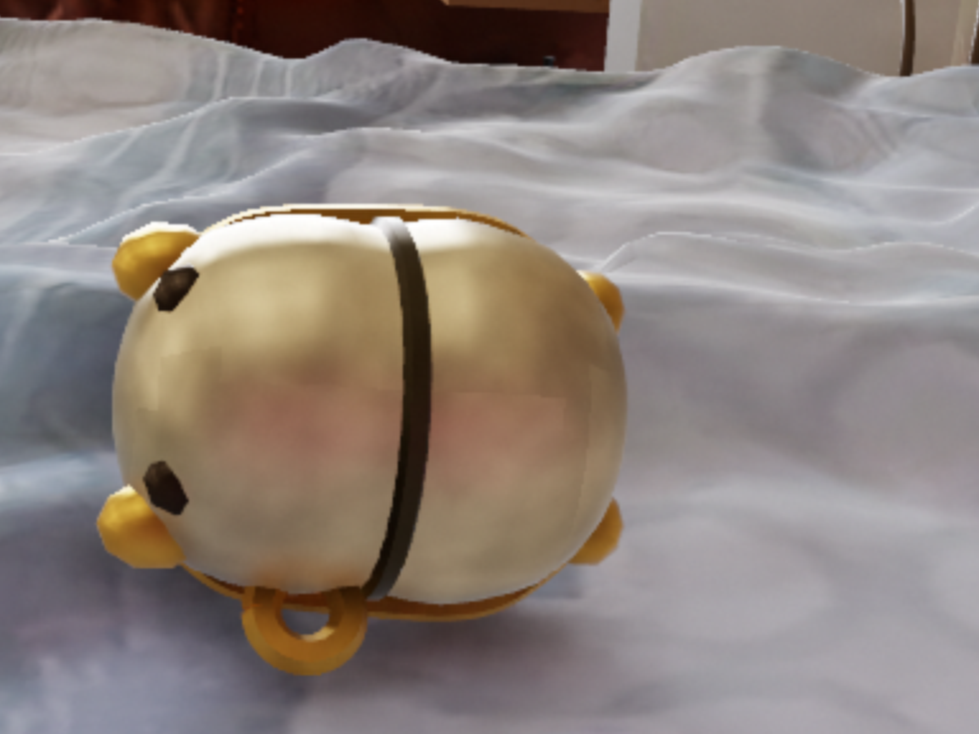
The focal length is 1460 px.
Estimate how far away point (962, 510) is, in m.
0.16
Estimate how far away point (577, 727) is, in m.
0.12
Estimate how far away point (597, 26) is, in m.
0.66
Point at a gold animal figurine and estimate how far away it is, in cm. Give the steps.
Pixel: (274, 403)
Edges: (114, 439), (627, 439)
Size in the image = 627 - 114 = 513 px
Real size ≈ 4.2 cm
Distance = focal length * real size / size in the image = 1460 * 4.2 / 513 = 12.0 cm
